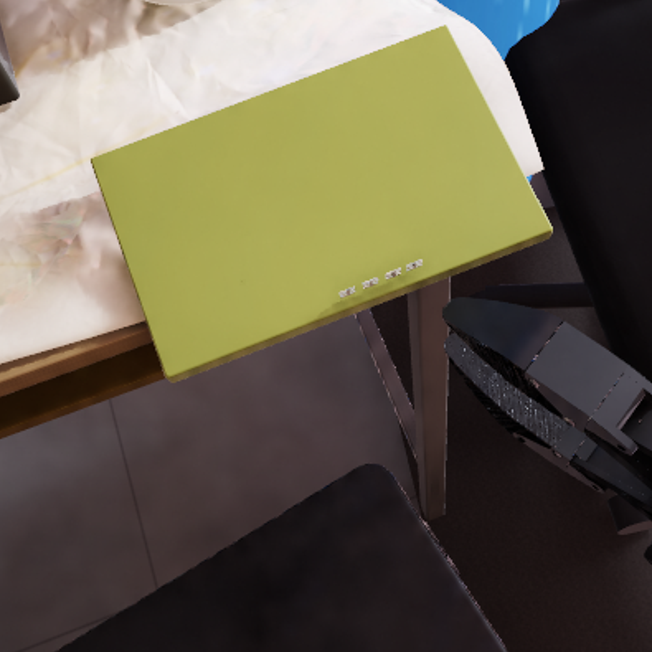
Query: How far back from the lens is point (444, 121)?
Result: 0.450 metres
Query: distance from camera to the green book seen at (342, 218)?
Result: 0.440 metres
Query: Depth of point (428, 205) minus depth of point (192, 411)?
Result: -0.793 metres
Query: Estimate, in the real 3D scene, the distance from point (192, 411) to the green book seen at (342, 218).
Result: 0.833 metres
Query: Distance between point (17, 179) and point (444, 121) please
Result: 0.241 metres
